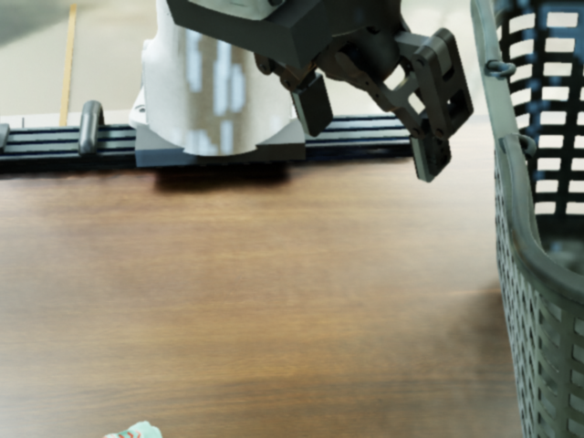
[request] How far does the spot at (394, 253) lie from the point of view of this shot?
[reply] 110.4 centimetres
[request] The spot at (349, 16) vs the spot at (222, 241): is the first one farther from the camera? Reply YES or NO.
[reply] NO
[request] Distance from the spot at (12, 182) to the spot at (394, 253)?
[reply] 40.1 centimetres
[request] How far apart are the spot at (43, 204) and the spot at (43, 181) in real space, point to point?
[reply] 4.2 centimetres
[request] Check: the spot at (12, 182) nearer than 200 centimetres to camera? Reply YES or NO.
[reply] YES
